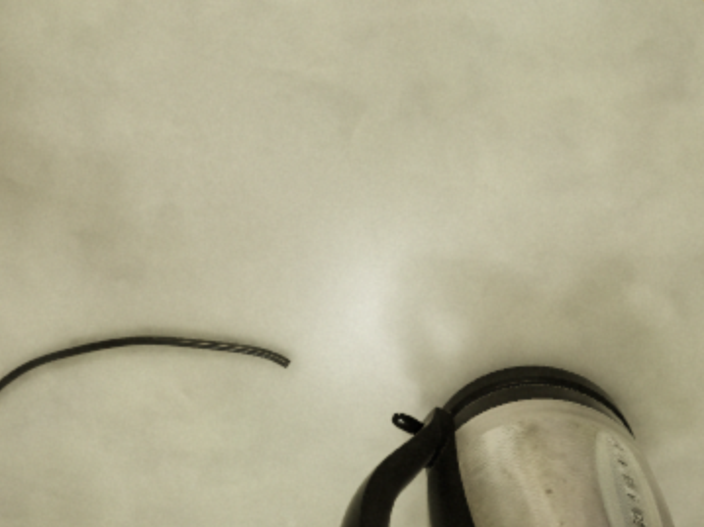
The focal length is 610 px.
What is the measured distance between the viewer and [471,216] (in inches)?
16.65

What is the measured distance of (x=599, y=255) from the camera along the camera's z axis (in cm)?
42.1

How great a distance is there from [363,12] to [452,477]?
29.8 cm

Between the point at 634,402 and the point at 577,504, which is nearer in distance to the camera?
the point at 577,504

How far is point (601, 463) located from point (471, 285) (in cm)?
14.5

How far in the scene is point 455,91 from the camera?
395 mm

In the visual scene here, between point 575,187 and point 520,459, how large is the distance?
0.182 meters

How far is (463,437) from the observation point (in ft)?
1.352

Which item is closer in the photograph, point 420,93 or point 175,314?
point 420,93

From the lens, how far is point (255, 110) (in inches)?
16.38

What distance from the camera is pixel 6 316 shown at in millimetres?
493

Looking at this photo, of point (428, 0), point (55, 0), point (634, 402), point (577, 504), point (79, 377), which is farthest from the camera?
point (79, 377)

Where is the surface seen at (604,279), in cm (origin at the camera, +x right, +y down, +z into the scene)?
(18.1, 1.1, 42.6)

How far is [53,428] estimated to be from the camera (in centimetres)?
52.4

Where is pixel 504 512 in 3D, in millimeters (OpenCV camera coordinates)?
(85, 138, 341)

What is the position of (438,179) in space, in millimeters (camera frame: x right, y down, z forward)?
(60, -58, 417)

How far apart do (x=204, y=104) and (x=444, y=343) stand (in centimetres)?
24.0

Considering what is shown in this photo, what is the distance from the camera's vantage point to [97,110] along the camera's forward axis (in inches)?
16.91

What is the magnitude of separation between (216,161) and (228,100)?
0.043 metres

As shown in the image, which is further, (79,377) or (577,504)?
(79,377)

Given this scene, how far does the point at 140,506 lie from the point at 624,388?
408mm

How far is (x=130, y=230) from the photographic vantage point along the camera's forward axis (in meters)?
0.457

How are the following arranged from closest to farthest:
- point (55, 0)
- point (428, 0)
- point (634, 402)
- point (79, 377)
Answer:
point (428, 0), point (55, 0), point (634, 402), point (79, 377)
